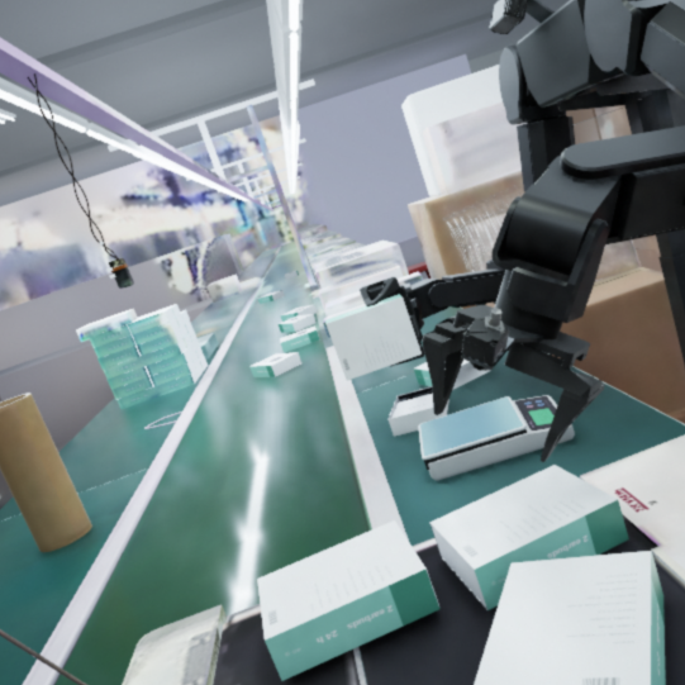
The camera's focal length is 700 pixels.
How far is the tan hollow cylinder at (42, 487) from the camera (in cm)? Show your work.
Actual size ≈ 26.6 cm
Endpoints: (1, 402), (69, 543)
Size in pixels = √((69 - 1)² + (543 - 402)²) = 157 px
Depth = focal length × actual size / size in pixels = 700 × 26.6 / 157 = 118.6 cm
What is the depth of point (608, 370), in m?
1.83
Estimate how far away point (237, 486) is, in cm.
121.7
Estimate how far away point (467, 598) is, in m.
0.55
